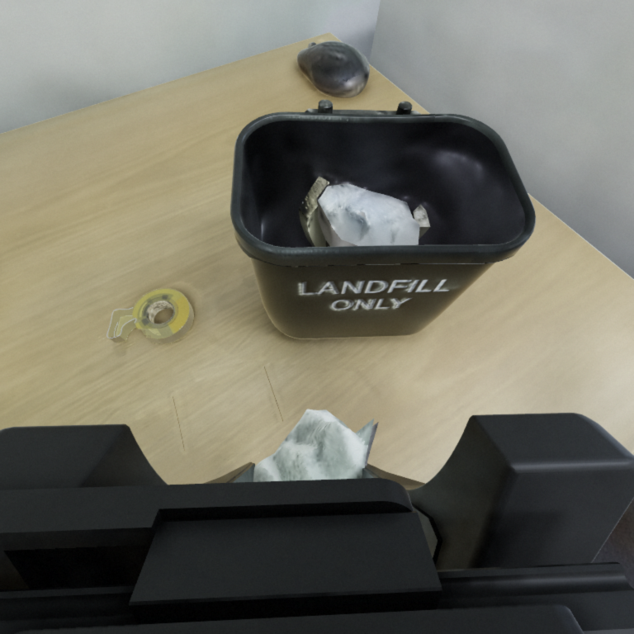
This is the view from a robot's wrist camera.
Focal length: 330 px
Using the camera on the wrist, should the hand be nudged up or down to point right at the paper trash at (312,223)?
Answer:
up
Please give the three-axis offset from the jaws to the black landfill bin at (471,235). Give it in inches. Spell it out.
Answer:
right by six inches, up by three inches, forward by six inches
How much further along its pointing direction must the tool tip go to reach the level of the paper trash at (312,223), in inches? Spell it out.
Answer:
seven inches
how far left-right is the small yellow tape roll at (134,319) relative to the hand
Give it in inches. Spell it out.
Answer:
left by six inches
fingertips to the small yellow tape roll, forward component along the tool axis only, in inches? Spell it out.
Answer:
eight inches
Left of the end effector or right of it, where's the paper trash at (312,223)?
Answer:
right
